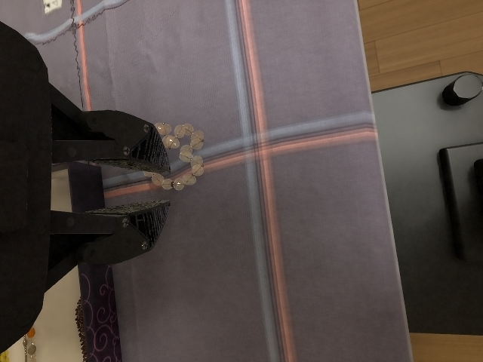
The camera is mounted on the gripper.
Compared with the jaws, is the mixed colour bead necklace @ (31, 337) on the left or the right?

Left

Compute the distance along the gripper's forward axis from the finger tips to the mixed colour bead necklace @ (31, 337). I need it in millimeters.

Roughly 37 millimeters

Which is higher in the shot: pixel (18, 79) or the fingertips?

Pixel (18, 79)

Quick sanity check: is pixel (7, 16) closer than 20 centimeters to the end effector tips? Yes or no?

No

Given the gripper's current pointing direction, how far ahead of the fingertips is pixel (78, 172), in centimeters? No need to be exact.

Roughly 1 centimeter

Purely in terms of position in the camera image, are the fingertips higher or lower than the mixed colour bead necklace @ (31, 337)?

Higher

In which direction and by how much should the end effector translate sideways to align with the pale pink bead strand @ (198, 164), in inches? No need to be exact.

Right 1 inch

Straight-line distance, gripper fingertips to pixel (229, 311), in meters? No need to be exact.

Roughly 0.12 meters

